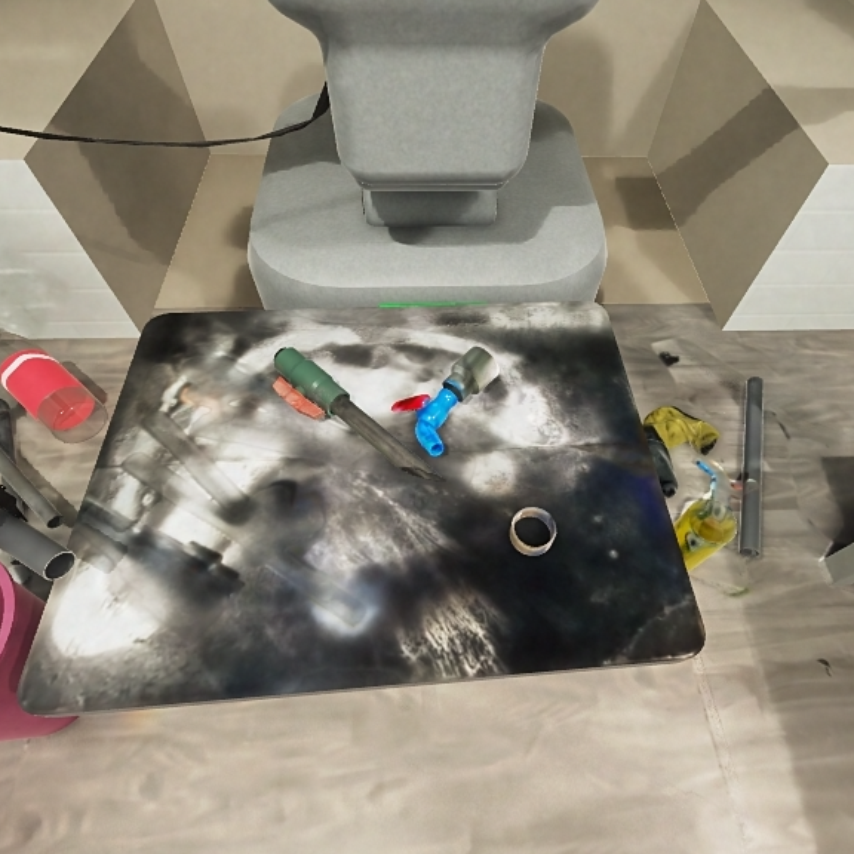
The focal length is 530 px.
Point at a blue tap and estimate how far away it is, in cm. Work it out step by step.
Location: (472, 368)
Edges: (415, 430), (494, 361)
Span in the image = sqrt((494 - 415)^2 + (430 - 361)^2) = 105 px
Physical span: about 12.1 cm
Distance from the camera = focal length * physical span / span in the image = 530 * 12.1 / 105 = 61.1 cm
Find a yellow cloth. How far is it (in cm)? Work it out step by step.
Location: (670, 423)
Edges: (646, 418), (716, 442)
Span in the image = sqrt((716 - 646)^2 + (442 - 418)^2) = 74 px
Physical span: about 12.3 cm
Distance from the camera = focal length * physical span / span in the image = 530 * 12.3 / 74 = 88.1 cm
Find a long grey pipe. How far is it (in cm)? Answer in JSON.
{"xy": [753, 439], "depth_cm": 90.5}
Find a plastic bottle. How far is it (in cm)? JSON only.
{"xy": [28, 369], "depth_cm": 85.9}
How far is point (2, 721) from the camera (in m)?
0.542
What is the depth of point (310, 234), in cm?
77.9
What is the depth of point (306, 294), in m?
0.762
